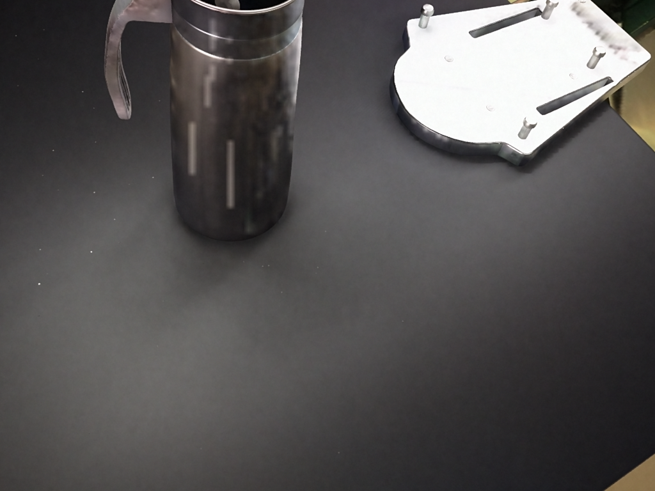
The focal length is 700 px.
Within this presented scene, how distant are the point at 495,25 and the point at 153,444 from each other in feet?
1.727

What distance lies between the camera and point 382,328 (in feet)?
1.800

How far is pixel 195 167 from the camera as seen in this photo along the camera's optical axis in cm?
49.4

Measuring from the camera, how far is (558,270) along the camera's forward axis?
59.9 centimetres

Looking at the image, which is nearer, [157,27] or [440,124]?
[440,124]

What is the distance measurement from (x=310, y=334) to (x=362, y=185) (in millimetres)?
151

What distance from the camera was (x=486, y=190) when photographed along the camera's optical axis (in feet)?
2.079

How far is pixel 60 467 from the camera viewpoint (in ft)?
1.526

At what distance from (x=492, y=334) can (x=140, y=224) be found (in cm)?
29.6

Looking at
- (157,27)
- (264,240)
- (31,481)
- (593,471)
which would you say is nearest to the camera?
(31,481)

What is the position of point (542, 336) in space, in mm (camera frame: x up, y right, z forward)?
(-73, 172, 564)

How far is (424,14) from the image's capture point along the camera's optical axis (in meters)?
0.685

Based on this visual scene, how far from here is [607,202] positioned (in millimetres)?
645

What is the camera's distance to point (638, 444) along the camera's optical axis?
528 millimetres

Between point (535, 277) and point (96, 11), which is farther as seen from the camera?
point (96, 11)

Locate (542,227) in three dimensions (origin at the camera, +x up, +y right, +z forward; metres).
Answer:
(0.016, 0.190, 0.620)

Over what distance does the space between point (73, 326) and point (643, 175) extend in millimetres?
525
